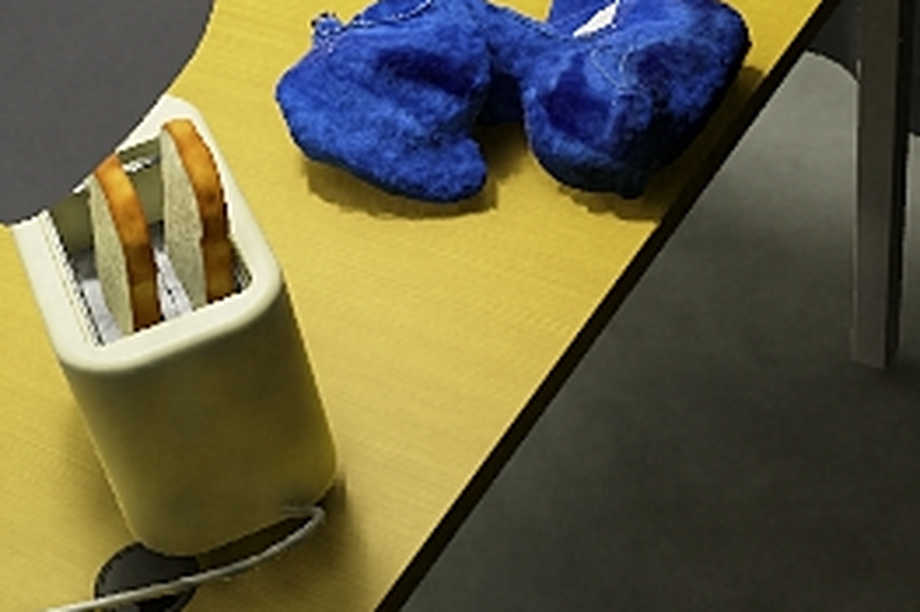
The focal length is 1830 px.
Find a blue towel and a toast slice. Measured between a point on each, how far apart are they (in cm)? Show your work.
Blue towel: pixel (421, 92), depth: about 121.4 cm
Toast slice: pixel (190, 173), depth: about 96.0 cm
Difference in the image plane: about 14.4 cm
Depth difference = 121.4 - 96.0 = 25.4 cm
Total distance = sqrt(difference in the image plane^2 + depth difference^2) = sqrt(14.4^2 + 25.4^2) = 29.2 cm
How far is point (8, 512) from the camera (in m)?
1.099
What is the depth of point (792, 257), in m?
2.179
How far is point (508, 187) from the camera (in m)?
1.229
